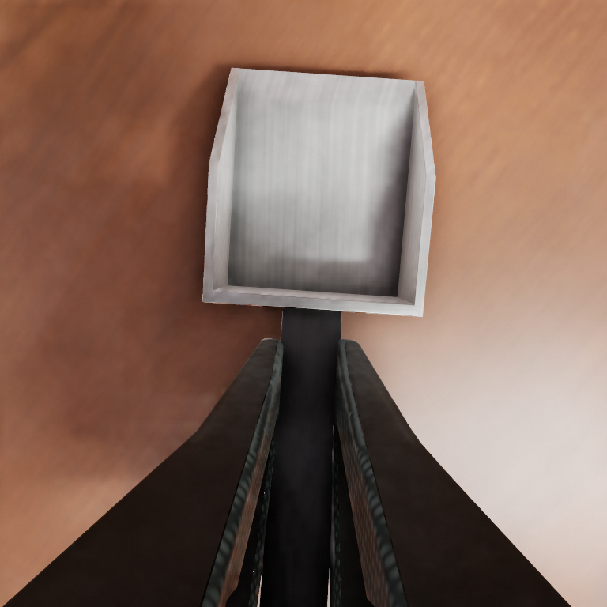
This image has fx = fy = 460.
Checking: how far is the spot at x=114, y=150 from my camera right now?
11.8 cm from the camera.

In terms of distance to the camera, which is greater: the spot at x=117, y=108 or the spot at x=419, y=234?
The spot at x=117, y=108 lies farther out.

how far between the spot at x=372, y=42 and the scoop at pixel x=288, y=217
Straight line: 5.0 cm.

Check which of the spot at x=317, y=360 and the spot at x=122, y=21 is farther from the camera.
The spot at x=122, y=21 is farther.

Is the scoop at pixel x=288, y=217 in excess of 14 cm from the lens? Yes or no?
No.

is the camera less than 20 cm away from the spot at x=149, y=380
Yes or no?
Yes.

Please report the distance between the lens and the spot at x=372, y=42.
The spot at x=372, y=42 sits about 11.5 cm away.

How far is it from the spot at x=122, y=21 over to the spot at x=317, y=360?
Around 9.7 cm.

